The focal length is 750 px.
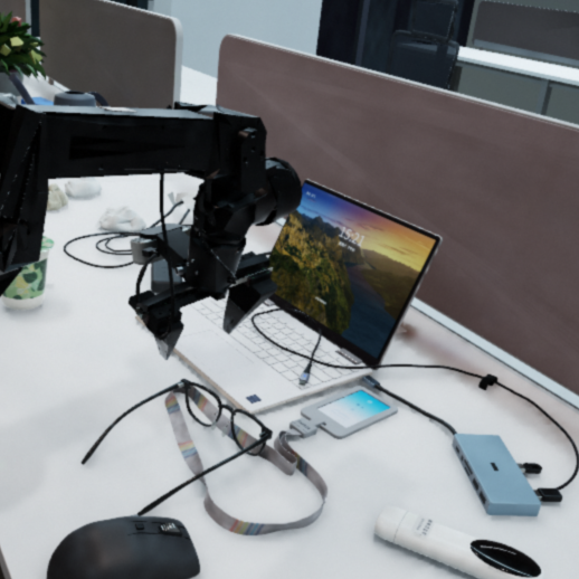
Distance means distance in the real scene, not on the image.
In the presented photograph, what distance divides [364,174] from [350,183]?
1.77 inches

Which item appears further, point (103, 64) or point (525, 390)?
point (103, 64)

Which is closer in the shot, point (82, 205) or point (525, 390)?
point (525, 390)

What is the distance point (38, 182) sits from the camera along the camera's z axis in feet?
1.65

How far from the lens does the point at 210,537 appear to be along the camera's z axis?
700 millimetres

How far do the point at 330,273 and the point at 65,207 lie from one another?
0.69m

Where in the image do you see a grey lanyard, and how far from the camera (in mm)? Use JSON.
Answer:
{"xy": [326, 417], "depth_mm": 903}

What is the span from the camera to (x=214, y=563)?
26.33 inches

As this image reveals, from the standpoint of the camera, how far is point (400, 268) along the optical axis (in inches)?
40.28

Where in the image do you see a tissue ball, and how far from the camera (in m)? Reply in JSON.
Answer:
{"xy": [132, 221], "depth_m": 1.445}

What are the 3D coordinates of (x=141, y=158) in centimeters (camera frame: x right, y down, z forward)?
(-11.8, -10.5, 59.5)

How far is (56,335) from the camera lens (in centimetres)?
102.6

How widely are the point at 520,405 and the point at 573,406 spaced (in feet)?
0.26

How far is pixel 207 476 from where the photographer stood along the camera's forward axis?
781 millimetres

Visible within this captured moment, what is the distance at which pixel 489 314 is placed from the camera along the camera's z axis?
109.4cm

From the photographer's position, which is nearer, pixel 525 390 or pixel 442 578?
pixel 442 578

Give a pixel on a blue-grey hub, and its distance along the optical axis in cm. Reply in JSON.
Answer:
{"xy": [482, 455], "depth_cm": 84.3}

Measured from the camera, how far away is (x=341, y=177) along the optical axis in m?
1.35

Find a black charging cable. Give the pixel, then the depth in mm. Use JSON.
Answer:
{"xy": [491, 379], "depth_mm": 1024}

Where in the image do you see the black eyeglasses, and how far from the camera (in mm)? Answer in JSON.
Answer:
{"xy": [240, 421], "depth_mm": 822}

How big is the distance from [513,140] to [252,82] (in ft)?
2.35

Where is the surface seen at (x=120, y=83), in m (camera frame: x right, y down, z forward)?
(-0.503, -0.613, 2.217)
